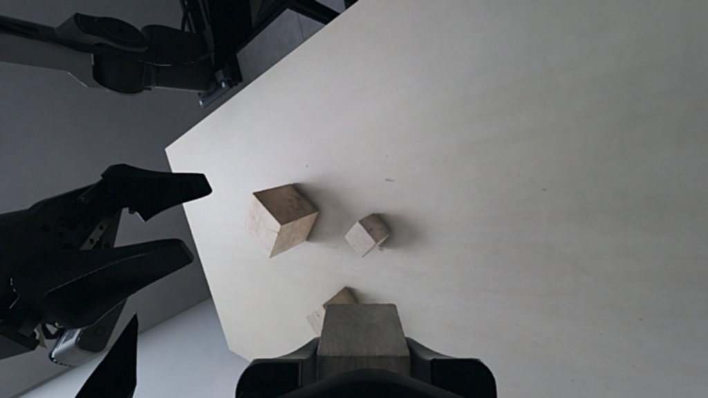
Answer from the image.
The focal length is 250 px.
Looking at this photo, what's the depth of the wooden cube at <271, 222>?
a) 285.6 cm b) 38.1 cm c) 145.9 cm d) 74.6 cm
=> b) 38.1 cm
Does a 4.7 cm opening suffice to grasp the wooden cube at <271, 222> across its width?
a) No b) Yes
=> a) No
